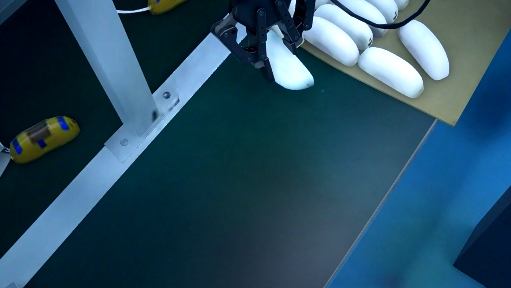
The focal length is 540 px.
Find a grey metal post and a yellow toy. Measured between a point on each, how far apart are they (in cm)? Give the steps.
Grey metal post: at (147, 112), depth ≈ 70.5 cm
Yellow toy: at (32, 143), depth ≈ 71.5 cm
Offset in the image plane ≈ 16.0 cm
Depth offset = 71.5 - 70.5 = 1.0 cm
Total distance = √(offset in the image plane² + depth offset²) = √(16.0² + 1.0²) = 16.0 cm
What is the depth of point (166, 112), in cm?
73.7
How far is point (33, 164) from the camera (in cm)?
73.7
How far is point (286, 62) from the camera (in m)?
0.673
